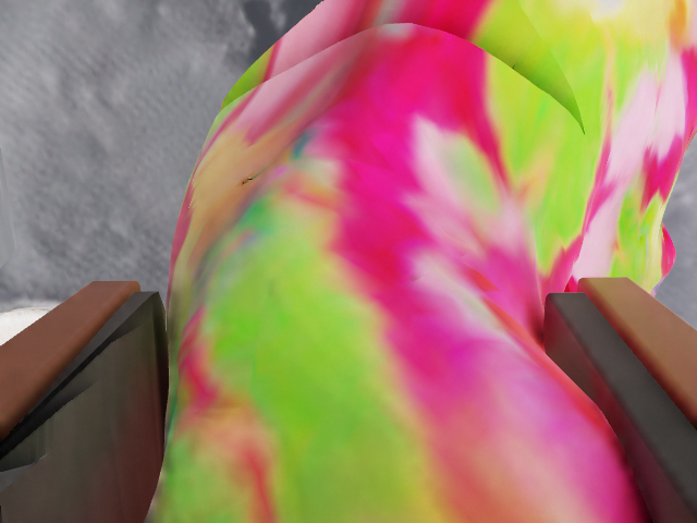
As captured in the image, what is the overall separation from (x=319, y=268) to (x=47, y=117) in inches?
6.81

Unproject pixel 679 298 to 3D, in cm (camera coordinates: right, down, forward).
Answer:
(8.8, 1.0, 19.0)

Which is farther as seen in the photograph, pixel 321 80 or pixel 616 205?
pixel 616 205

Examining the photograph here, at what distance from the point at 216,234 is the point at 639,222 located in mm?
94

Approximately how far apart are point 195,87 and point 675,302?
14.6 cm

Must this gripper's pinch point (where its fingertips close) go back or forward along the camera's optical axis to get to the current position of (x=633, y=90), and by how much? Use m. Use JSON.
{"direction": "forward", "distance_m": 0.032}

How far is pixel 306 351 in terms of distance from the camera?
0.046m

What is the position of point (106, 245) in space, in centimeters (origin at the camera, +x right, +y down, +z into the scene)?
(-6.9, -0.4, 20.4)

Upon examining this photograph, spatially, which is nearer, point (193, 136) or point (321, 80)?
point (321, 80)

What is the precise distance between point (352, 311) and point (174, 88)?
0.576 ft

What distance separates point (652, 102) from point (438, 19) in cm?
4.5

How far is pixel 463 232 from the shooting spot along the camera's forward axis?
60 millimetres

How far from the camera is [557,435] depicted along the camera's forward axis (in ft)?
0.127

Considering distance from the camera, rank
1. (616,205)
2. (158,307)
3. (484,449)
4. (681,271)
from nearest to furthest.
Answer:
(484,449), (158,307), (616,205), (681,271)

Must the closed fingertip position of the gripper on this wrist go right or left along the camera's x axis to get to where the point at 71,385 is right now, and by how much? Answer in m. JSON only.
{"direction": "left", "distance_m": 0.018}

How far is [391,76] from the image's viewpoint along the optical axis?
64mm

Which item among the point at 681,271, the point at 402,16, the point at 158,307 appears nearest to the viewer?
the point at 158,307

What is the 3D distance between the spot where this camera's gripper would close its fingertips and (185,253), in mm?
22

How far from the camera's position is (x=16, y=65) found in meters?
0.194

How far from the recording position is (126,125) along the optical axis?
0.670 ft

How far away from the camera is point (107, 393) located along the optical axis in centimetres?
4.8

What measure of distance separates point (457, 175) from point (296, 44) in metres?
0.034

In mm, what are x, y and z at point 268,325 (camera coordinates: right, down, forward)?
(-5, 4, 48)

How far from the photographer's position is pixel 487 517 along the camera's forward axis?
0.036m

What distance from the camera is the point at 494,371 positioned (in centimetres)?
4.2

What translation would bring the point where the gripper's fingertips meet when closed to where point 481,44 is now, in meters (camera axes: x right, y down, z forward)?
(0.014, -0.039, 0.016)
